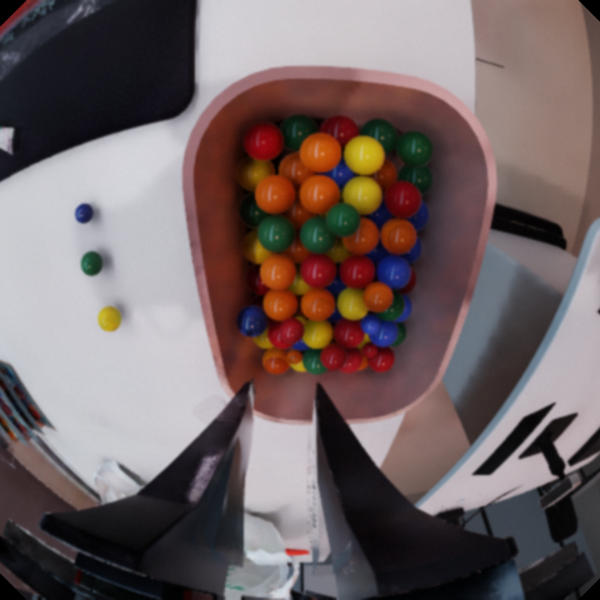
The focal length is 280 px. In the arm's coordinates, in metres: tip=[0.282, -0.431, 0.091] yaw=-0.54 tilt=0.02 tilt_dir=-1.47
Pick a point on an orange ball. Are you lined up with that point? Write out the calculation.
Orange ball: at (286, 299)
Going straight down, the gripper lands at: (286, 338)
Offset right in the image ≈ 0.001 m
Offset up in the image ≈ 0.016 m
Image right, in the arm's axes = (cos(yaw), sin(yaw)) = (cos(-0.54), sin(-0.54)) = (0.858, -0.514)
Image up, in the arm's axes = (-sin(yaw), cos(yaw)) = (0.514, 0.858)
Move = offset right × image right + offset up × image up = 0.001 × (0.858, -0.514) + 0.016 × (0.514, 0.858) = (0.009, 0.013) m
New position = tip + move = (0.282, -0.431) + (0.009, 0.013) = (0.291, -0.418) m
Length of the move = √(0.009² + 0.013²) = 0.016 m
Lined up (within 0.02 m)? 0.016 < 0.02, so yes
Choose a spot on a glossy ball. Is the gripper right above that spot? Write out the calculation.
Glossy ball: at (313, 264)
Going straight down, the gripper lands at: (286, 338)
Offset right in the image ≈ 0.013 m
Offset up in the image ≈ 0.035 m
Image right, in the arm's axes = (cos(yaw), sin(yaw)) = (cos(-0.54), sin(-0.54)) = (0.858, -0.514)
Image up, in the arm's axes = (-sin(yaw), cos(yaw)) = (0.514, 0.858)
Move = offset right × image right + offset up × image up = 0.013 × (0.858, -0.514) + 0.035 × (0.514, 0.858) = (0.029, 0.023) m
New position = tip + move = (0.282, -0.431) + (0.029, 0.023) = (0.311, -0.408) m
Length of the move = √(0.029² + 0.023²) = 0.037 m
Lined up (within 0.02 m)? 0.037 ≥ 0.02, so no
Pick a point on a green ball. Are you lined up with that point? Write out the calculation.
Green ball: at (276, 226)
Going straight down, the gripper lands at: (286, 338)
Offset right in the image ≈ -0.003 m
Offset up in the image ≈ 0.052 m
Image right, in the arm's axes = (cos(yaw), sin(yaw)) = (cos(-0.54), sin(-0.54)) = (0.858, -0.514)
Image up, in the arm's axes = (-sin(yaw), cos(yaw)) = (0.514, 0.858)
Move = offset right × image right + offset up × image up = -0.003 × (0.858, -0.514) + 0.052 × (0.514, 0.858) = (0.024, 0.046) m
New position = tip + move = (0.282, -0.431) + (0.024, 0.046) = (0.306, -0.385) m
Length of the move = √(0.024² + 0.046²) = 0.052 m
Lined up (within 0.02 m)? 0.052 ≥ 0.02, so no
